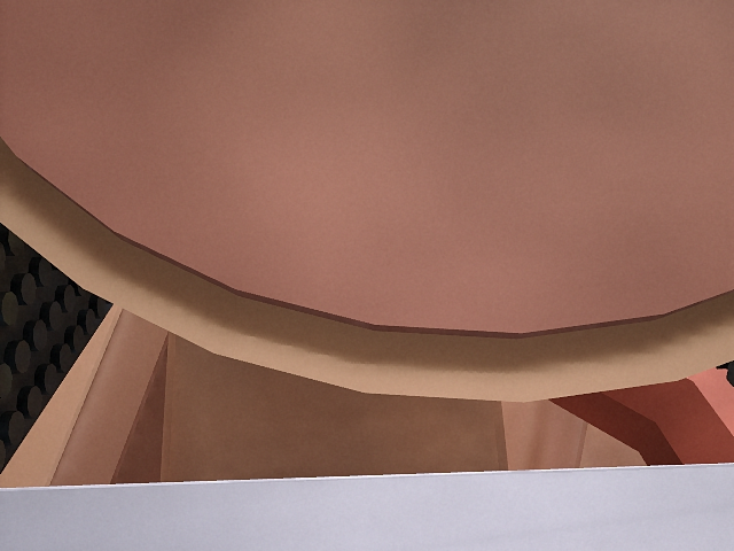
Question: farther from camera: the point at 107,286 or the point at 45,348?
Answer: The point at 45,348.

Question: How far does the camera sit from the point at 64,138? Round it.
Answer: Approximately 5 cm.

Question: What's the z-distance of the point at 443,124 from the camera? Round it.
Answer: Approximately 5 cm.

Question: is the point at 173,292 closer than 10 cm to the camera
Answer: Yes.

Question: Could you estimate how far the point at 202,172 is from the camera? Round it.
Answer: Approximately 5 cm.

Question: Judging from the image, how far is the point at 443,124 from the point at 95,524? Round it.
Answer: Approximately 3 cm.

